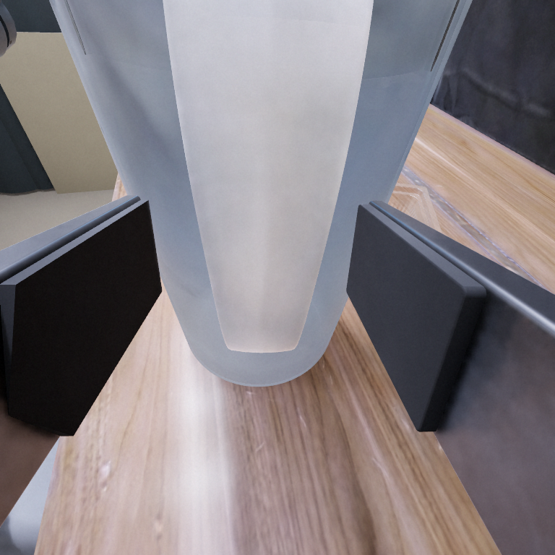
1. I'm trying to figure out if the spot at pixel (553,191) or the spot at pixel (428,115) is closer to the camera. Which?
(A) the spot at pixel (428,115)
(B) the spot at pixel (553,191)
B
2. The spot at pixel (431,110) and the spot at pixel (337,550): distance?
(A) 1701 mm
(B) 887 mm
B
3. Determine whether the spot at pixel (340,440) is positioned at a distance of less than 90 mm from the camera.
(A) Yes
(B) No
B
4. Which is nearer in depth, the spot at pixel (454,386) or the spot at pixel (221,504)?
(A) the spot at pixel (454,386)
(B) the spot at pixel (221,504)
A
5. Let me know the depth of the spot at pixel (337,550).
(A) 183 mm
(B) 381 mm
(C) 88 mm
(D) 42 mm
A
